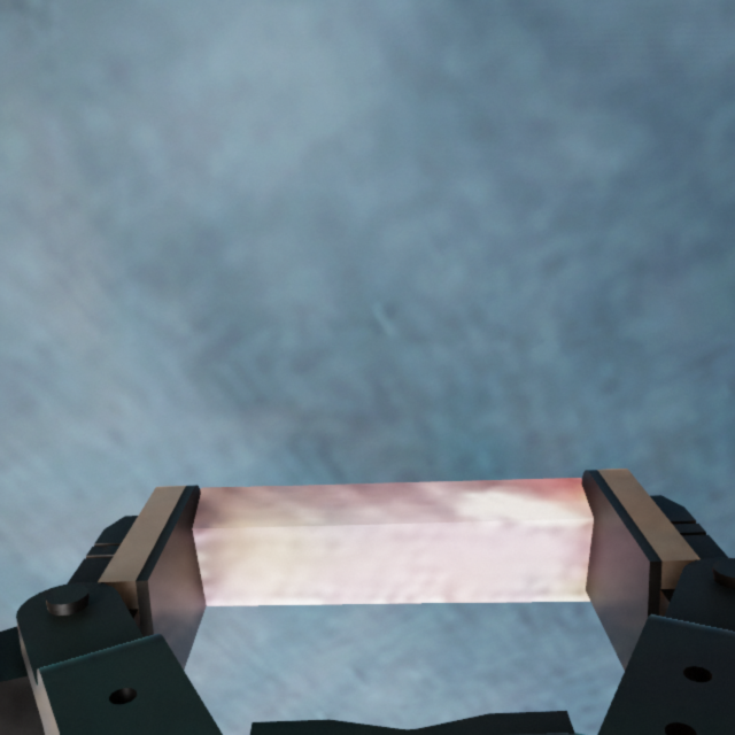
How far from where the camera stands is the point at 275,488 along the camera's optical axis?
152mm

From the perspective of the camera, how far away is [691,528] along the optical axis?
5.22 inches

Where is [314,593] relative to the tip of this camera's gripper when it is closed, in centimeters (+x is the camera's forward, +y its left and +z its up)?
(-0.1, 1.4, -1.0)

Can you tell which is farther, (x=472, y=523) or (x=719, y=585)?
(x=472, y=523)

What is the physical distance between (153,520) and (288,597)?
0.101ft

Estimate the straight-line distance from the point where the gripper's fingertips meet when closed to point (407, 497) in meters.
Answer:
0.007

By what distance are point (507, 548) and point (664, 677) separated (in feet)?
0.220

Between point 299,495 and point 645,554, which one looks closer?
point 645,554

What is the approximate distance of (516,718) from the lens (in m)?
0.086

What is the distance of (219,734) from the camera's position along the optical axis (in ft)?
0.245

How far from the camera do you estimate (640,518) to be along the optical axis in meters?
0.127

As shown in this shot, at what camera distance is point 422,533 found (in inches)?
5.70

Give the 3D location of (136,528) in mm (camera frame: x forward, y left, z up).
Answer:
(131, 34, -24)

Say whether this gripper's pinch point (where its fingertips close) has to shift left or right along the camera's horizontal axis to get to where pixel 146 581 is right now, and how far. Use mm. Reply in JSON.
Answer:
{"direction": "left", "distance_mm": 33}

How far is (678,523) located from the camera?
0.135 meters

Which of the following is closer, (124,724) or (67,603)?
(124,724)

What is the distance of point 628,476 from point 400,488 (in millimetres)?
38

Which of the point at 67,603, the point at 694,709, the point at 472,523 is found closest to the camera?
the point at 694,709

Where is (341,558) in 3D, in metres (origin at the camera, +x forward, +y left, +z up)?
(0.147, 0.004, -0.032)

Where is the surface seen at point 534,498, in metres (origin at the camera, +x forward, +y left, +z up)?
(0.148, -0.028, -0.022)

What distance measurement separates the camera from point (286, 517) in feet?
0.478

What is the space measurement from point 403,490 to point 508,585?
2.4 cm

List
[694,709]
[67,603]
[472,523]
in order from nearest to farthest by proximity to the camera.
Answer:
[694,709], [67,603], [472,523]

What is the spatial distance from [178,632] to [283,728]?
49mm

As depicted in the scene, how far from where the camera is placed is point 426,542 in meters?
0.146

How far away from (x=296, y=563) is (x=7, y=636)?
0.164 ft
